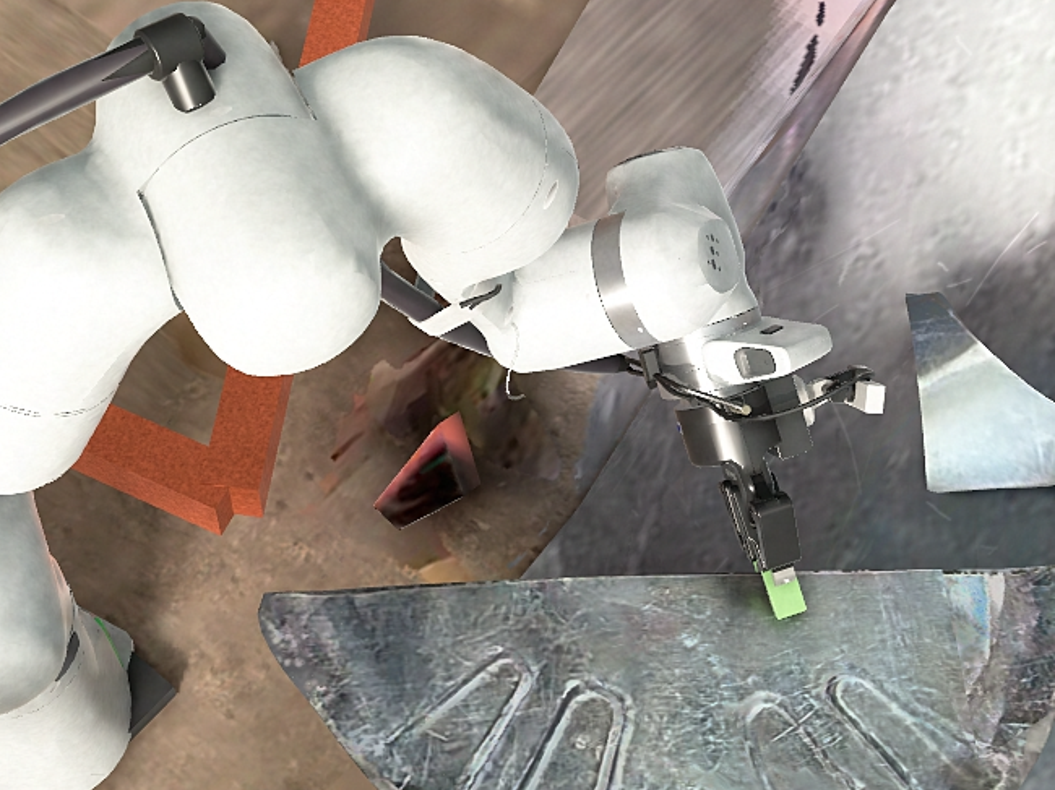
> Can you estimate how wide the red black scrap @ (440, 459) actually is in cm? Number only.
5
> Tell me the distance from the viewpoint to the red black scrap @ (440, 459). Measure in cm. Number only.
156
